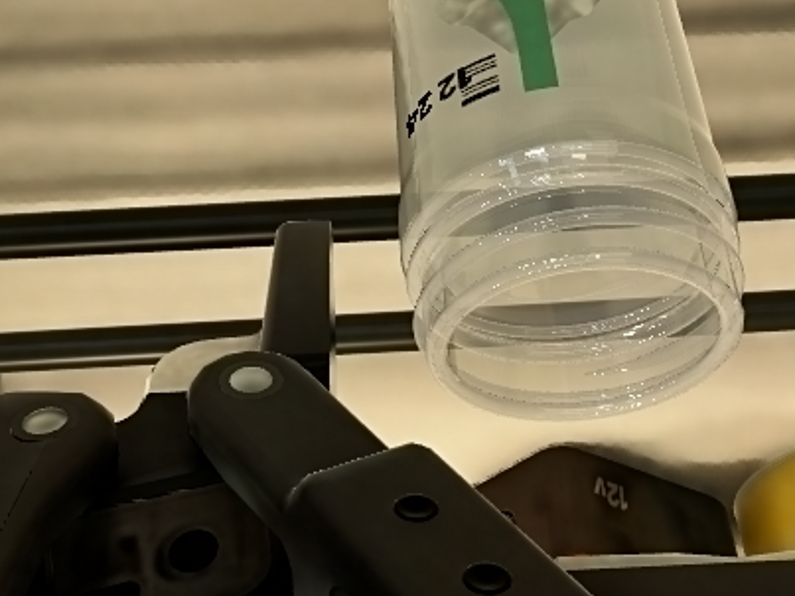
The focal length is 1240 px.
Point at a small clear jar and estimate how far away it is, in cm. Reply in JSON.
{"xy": [527, 200], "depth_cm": 15.8}
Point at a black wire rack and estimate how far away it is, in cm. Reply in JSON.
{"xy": [10, 231], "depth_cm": 23.3}
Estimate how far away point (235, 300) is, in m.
0.337
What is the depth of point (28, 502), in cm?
10.1
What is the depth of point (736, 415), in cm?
39.9
